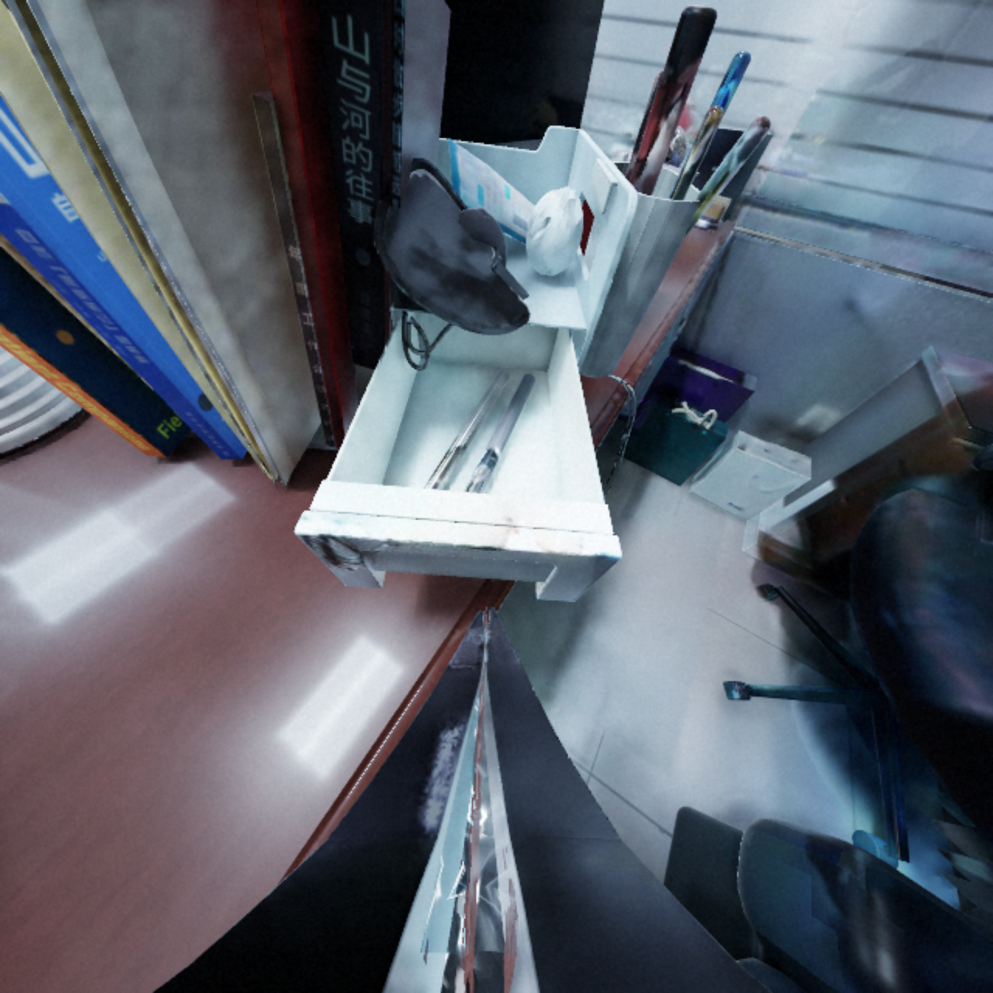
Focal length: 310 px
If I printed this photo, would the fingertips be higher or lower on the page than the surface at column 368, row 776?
higher

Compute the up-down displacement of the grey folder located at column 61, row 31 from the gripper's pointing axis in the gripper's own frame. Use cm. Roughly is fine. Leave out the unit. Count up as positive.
15

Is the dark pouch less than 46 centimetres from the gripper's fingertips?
yes

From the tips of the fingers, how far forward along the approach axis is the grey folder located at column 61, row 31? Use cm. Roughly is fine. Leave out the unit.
4

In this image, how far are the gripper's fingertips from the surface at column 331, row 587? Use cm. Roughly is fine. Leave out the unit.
16

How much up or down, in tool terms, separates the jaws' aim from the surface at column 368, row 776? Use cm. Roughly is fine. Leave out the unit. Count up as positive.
-12

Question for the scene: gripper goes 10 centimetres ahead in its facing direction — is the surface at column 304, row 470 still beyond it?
yes

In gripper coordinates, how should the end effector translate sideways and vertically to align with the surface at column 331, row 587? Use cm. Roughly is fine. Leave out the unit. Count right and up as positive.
-11, -7

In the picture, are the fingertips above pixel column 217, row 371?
no

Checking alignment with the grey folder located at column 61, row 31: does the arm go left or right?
left

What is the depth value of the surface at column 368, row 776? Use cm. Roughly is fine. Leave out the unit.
16

